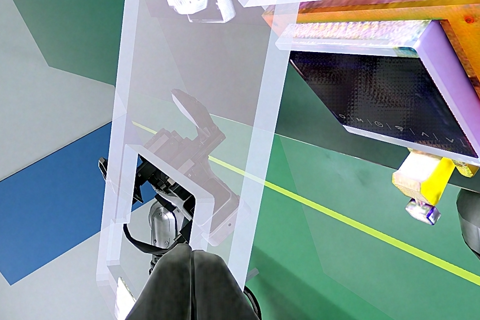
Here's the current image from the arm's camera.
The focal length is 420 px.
1. Determine whether the gripper is lined up with the spot at 330,22 to a tolerance of 3.9 centimetres.
Nope
2. Is the spot at 370,107 positioned to the left or right of the gripper in this frame?
right
3. In image space from the wrist cam, does the gripper go up or down toward the spot at 370,107?
up
4. Measure the sideways offset of the spot at 324,114 from the jaws. Measure in centimeters.
right: 15.3
5. How far ahead of the fingertips is the spot at 370,107, measured along the gripper's pointing direction, in centimeters? Number only.
10.7
6. Quick check: fingertips to the spot at 330,22, along the approach axis, how far, in centimeters? Number only.
10.5
